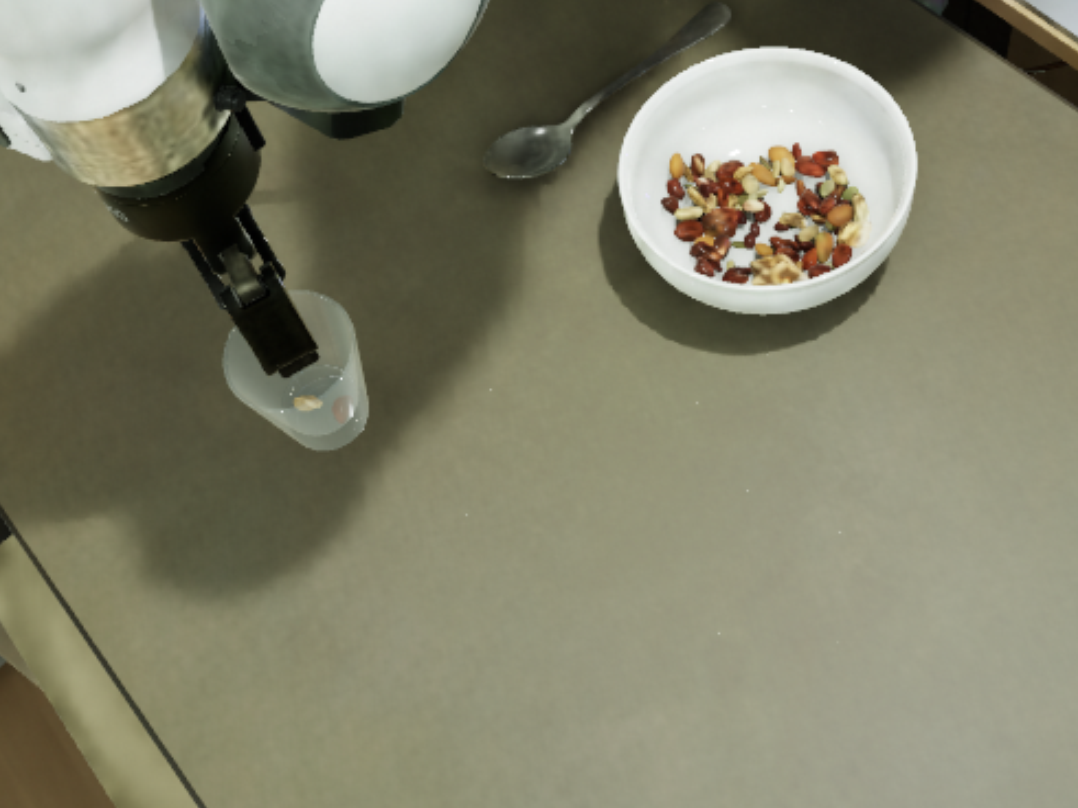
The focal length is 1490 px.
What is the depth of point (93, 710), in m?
1.164
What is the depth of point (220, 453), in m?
0.898
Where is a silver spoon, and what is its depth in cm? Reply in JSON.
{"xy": [539, 143], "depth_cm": 95.2}
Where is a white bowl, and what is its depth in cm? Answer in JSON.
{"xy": [754, 102], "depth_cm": 89.7}
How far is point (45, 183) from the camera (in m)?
1.029
